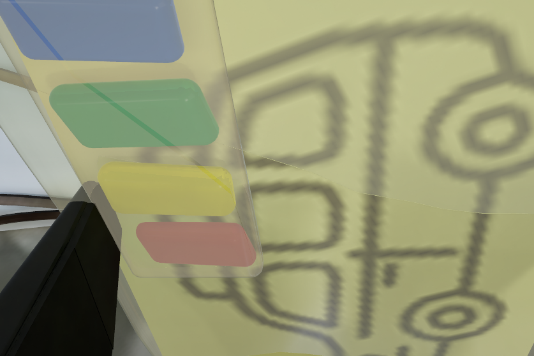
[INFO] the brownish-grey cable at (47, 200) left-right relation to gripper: Left
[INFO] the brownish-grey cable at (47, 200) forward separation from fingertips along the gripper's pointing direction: 228 millimeters
